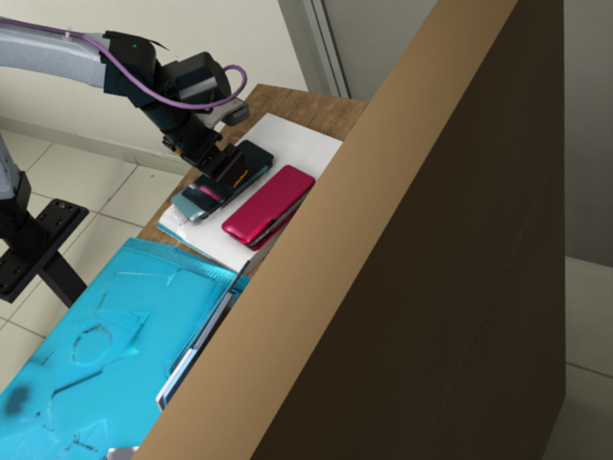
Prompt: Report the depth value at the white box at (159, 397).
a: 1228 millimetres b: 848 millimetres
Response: b: 848 millimetres

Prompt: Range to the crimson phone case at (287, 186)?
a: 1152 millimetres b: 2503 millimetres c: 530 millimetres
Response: a: 1152 millimetres

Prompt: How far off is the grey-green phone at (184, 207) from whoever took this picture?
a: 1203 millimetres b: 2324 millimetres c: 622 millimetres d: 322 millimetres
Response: a: 1203 millimetres

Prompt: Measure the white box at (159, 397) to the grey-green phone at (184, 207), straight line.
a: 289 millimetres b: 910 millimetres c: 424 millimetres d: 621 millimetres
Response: c: 424 millimetres

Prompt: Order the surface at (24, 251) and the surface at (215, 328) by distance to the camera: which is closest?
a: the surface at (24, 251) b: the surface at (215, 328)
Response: b: the surface at (215, 328)

